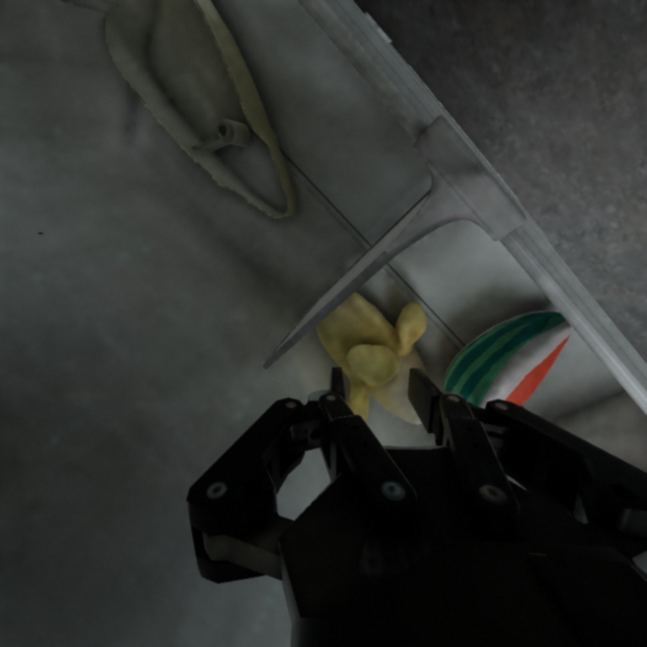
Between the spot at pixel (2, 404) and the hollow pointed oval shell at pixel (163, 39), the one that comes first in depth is the spot at pixel (2, 404).
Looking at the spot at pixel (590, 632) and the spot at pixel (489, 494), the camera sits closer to the spot at pixel (590, 632).
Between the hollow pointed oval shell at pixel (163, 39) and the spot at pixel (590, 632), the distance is 11 inches.
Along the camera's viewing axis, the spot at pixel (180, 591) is 5 inches out.
